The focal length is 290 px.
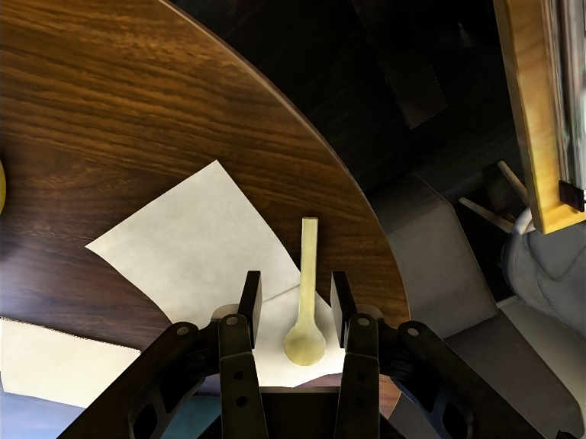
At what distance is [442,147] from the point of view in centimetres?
124.5

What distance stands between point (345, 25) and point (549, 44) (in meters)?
0.841

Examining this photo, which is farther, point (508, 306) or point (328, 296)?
point (508, 306)

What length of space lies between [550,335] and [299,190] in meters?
1.882

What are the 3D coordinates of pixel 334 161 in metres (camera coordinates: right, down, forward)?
(0.026, -0.036, 0.185)

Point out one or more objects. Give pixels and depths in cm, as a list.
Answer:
- cream spoon (309, 347): 26.5 cm

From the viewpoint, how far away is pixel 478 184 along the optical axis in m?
1.335

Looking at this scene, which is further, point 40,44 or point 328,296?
point 328,296

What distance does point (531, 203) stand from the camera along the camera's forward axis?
0.467 m

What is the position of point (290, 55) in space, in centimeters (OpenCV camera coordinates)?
(-1.0, -59.6, 106.1)

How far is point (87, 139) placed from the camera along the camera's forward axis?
6.97 inches

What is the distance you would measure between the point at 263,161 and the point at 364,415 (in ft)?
0.468

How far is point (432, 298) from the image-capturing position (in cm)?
114.4

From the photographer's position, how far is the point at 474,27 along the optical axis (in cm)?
54.2

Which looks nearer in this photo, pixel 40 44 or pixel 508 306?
pixel 40 44

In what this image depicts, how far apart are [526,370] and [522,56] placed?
1.169m

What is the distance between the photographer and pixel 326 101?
1142mm

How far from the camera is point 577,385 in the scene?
1.266 meters
